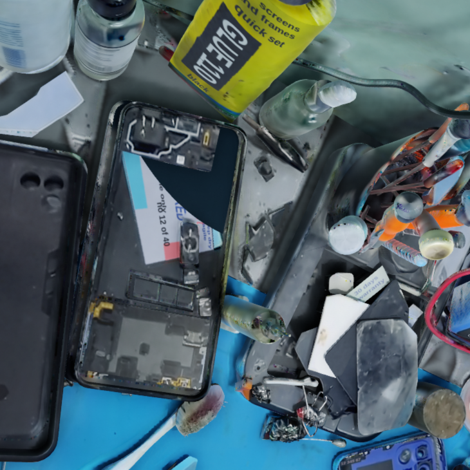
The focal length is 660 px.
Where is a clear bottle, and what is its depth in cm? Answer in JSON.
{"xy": [96, 53], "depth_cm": 34.2}
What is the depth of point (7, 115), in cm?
36.7
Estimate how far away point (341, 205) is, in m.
0.390
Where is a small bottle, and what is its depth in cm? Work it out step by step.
Location: (290, 106)
Edge pixels: (281, 91), (306, 132)
Apparent span = sqrt((306 - 281)^2 + (132 - 91)^2) = 48 px
Actual span ≈ 2.8 cm
Depth = focal length * actual span / apparent span = 660 * 2.8 / 48 = 38.5 cm
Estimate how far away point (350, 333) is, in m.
0.403
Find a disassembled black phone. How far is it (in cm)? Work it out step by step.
Location: (133, 219)
Edge pixels: (139, 395), (190, 114)
Apparent span = sqrt((190 - 139)^2 + (395 - 114)^2) = 286 px
Actual span ≈ 16.7 cm
Depth = focal length * actual span / apparent span = 660 * 16.7 / 286 = 38.5 cm
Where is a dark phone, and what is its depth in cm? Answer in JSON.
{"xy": [190, 188], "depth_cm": 39.2}
